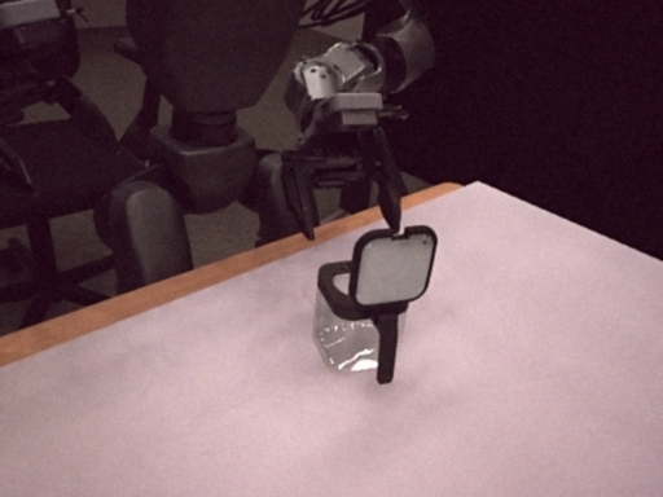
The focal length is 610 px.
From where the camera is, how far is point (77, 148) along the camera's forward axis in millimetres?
1448

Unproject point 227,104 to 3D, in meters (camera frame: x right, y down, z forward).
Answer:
(-0.133, -0.184, 0.780)

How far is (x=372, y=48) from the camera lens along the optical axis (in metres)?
0.686

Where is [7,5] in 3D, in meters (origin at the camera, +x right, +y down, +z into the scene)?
(-0.221, -0.166, 0.417)

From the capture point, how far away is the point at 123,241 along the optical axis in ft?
2.489

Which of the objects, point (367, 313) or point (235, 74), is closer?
point (367, 313)

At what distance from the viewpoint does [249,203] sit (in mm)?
951

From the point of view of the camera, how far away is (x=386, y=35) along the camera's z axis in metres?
0.728

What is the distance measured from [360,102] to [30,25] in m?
0.266

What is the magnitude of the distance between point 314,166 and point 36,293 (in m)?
1.182

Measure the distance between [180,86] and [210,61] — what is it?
47 mm

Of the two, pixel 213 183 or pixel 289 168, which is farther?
pixel 213 183

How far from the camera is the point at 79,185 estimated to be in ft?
4.210

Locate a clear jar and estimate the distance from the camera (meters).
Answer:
[354, 309], 0.528 meters

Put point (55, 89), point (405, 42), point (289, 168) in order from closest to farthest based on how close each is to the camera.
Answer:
point (55, 89)
point (289, 168)
point (405, 42)

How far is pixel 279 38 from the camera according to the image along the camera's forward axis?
75.2cm

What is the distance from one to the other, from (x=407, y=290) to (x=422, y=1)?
1.409 feet

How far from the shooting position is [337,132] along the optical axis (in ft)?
1.960
